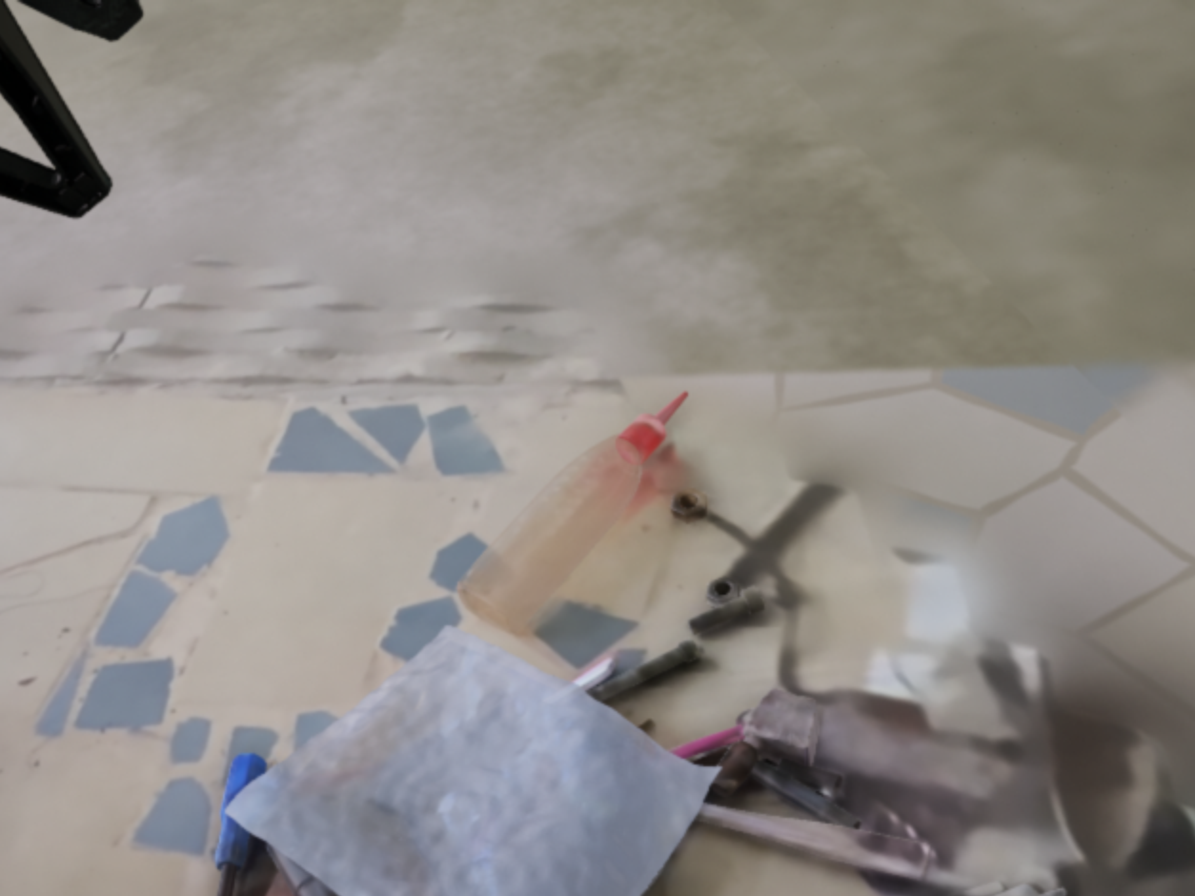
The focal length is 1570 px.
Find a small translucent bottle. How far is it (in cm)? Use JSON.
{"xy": [513, 590], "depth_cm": 69.7}
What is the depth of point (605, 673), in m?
0.669
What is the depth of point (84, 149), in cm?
40.5
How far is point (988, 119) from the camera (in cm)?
90.4
